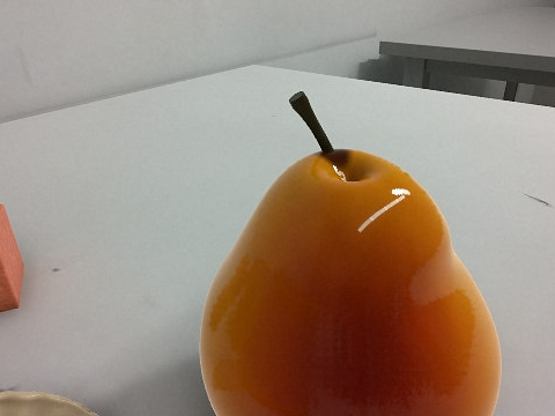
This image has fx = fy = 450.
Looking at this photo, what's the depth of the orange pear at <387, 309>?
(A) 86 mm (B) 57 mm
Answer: A
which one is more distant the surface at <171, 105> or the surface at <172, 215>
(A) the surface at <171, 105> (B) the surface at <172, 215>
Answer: A
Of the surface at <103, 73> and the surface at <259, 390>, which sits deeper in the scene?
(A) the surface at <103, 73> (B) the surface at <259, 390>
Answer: A
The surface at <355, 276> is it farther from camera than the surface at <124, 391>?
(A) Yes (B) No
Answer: B
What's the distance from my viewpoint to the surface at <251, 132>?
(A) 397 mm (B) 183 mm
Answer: A
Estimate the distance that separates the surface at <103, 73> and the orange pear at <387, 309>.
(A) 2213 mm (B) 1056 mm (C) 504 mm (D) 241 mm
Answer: C
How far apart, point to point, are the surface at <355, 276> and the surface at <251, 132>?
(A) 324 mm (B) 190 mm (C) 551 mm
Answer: A
